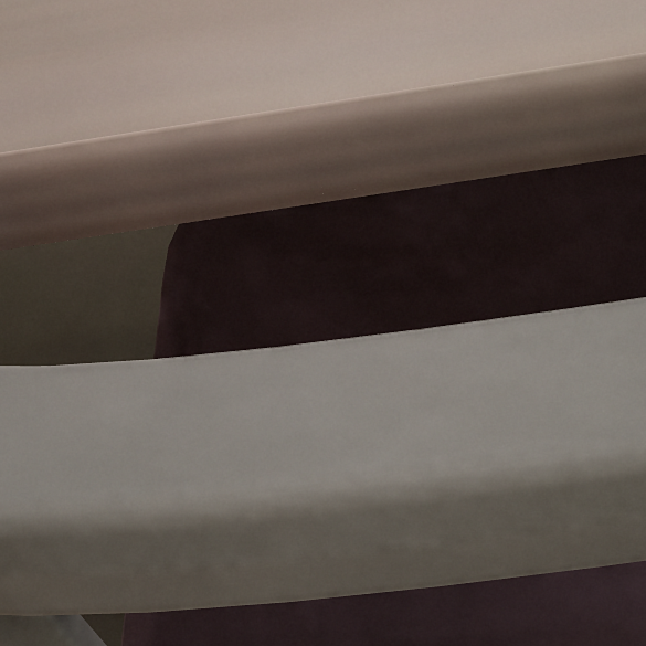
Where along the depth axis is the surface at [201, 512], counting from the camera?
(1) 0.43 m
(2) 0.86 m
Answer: 2
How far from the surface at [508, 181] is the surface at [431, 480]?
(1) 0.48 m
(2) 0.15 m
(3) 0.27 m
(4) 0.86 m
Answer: 1
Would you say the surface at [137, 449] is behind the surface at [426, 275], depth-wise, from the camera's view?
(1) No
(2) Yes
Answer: 1
